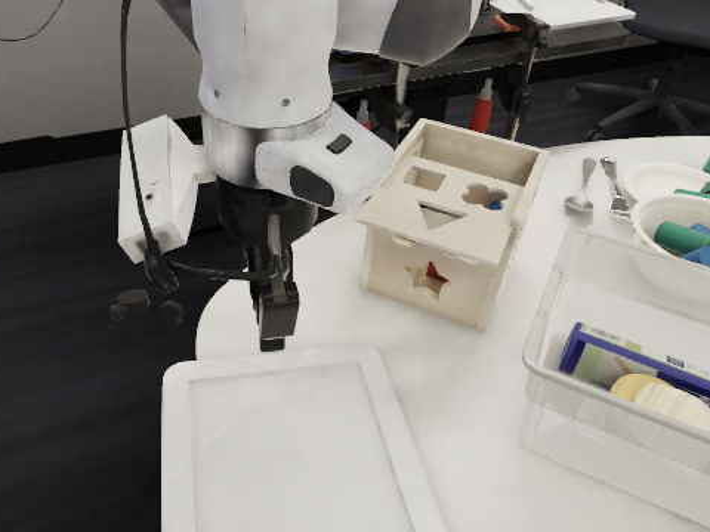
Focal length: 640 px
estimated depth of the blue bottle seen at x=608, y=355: 58 centimeters
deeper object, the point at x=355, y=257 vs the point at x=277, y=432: The point at x=355, y=257
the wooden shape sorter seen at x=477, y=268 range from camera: 61 centimeters
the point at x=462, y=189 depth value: 61 centimeters
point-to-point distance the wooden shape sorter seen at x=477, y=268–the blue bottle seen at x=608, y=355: 14 centimeters
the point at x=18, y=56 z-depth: 190 centimeters
